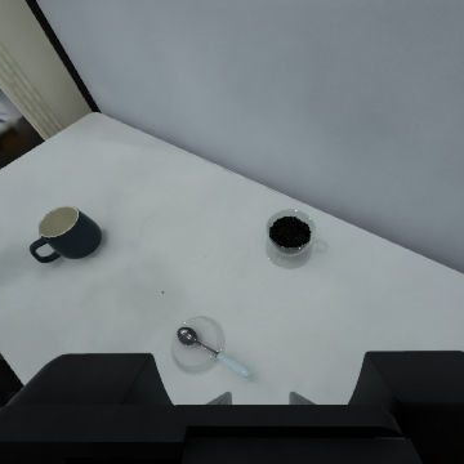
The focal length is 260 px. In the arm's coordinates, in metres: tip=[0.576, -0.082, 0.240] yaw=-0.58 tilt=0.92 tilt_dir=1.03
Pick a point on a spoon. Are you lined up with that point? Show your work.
Spoon: pixel (182, 333)
Going straight down, the gripper lands at: (270, 408)
Gap right in the image ~ -0.148 m
Gap up in the image ~ 0.107 m
Image right, in the arm's axes = (cos(yaw), sin(yaw)) = (cos(-0.58), sin(-0.58)) = (0.836, -0.548)
Image up, in the arm's axes = (-sin(yaw), cos(yaw)) = (0.548, 0.836)
Move = gap right * image right + gap up * image up = -0.148 * (0.836, -0.548) + 0.107 * (0.548, 0.836) = (-0.065, 0.171) m
New position = tip + move = (0.576, -0.082) + (-0.065, 0.171) = (0.511, 0.089) m
Distance to move = sqrt((-0.065)**2 + 0.171**2) = 0.183 m
Lined up (within 0.02 m)? 0.183 >= 0.02, so no
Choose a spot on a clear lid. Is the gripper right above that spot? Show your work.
Clear lid: pixel (195, 360)
Going straight down, the gripper lands at: (270, 408)
Gap right in the image ~ -0.120 m
Gap up in the image ~ 0.065 m
Image right, in the arm's axes = (cos(yaw), sin(yaw)) = (cos(-0.58), sin(-0.58)) = (0.836, -0.548)
Image up, in the arm's axes = (-sin(yaw), cos(yaw)) = (0.548, 0.836)
Move = gap right * image right + gap up * image up = -0.120 * (0.836, -0.548) + 0.065 * (0.548, 0.836) = (-0.065, 0.120) m
New position = tip + move = (0.576, -0.082) + (-0.065, 0.120) = (0.511, 0.038) m
Distance to move = sqrt((-0.065)**2 + 0.120**2) = 0.136 m
Lined up (within 0.02 m)? 0.136 >= 0.02, so no
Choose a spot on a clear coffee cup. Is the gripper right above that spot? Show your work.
Clear coffee cup: pixel (284, 255)
Going straight down, the gripper lands at: (270, 408)
Gap right in the image ~ 0.036 m
Gap up in the image ~ 0.226 m
Image right, in the arm's axes = (cos(yaw), sin(yaw)) = (cos(-0.58), sin(-0.58)) = (0.836, -0.548)
Image up, in the arm's axes = (-sin(yaw), cos(yaw)) = (0.548, 0.836)
Move = gap right * image right + gap up * image up = 0.036 * (0.836, -0.548) + 0.226 * (0.548, 0.836) = (0.154, 0.169) m
New position = tip + move = (0.576, -0.082) + (0.154, 0.169) = (0.730, 0.087) m
Distance to move = sqrt(0.154**2 + 0.169**2) = 0.229 m
Lined up (within 0.02 m)? 0.229 >= 0.02, so no
